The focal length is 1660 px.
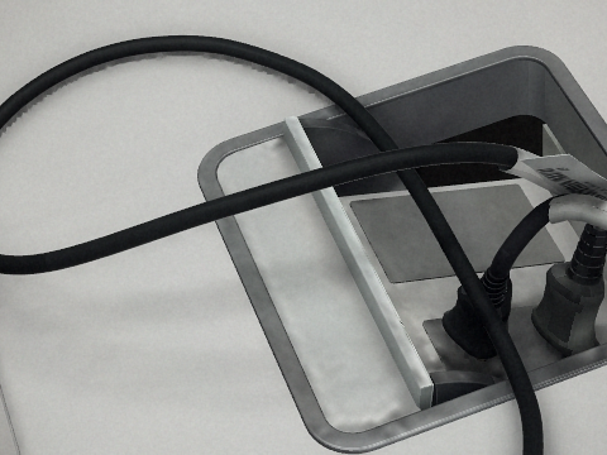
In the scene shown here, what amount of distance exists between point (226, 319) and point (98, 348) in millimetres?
48

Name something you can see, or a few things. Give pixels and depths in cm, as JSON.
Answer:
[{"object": "plug", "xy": [559, 316], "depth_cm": 63.0}, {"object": "power outlet box", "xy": [367, 382], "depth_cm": 58.4}]

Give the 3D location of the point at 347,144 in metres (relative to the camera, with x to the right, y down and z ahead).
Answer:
(0.018, -0.034, 0.674)

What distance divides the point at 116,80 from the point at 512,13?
0.171 meters

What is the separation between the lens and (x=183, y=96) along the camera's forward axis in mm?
692

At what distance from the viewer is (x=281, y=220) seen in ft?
2.094

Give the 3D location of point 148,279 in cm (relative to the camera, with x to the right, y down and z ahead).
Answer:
(-5.9, 2.0, 62.8)

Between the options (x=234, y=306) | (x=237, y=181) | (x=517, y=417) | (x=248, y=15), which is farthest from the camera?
(x=248, y=15)

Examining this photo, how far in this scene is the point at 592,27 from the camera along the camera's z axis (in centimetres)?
69.3

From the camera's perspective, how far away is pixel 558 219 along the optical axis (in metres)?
0.575

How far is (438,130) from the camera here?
0.698 meters

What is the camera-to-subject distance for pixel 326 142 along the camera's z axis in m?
0.669

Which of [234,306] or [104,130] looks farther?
[104,130]

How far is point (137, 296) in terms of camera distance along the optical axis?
2.046 ft

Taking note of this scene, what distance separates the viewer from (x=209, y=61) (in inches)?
27.75

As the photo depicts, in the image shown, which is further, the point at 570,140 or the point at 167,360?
the point at 570,140

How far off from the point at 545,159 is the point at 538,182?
0.062 ft

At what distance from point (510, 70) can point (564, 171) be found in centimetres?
13.6
